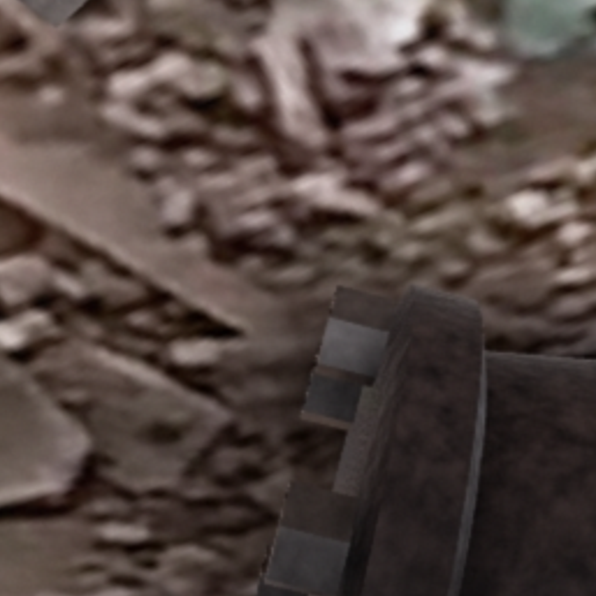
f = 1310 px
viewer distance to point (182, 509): 0.211 m
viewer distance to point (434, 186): 0.175 m
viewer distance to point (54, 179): 0.174 m
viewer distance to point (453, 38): 0.161 m
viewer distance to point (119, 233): 0.179 m
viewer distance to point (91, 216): 0.178 m
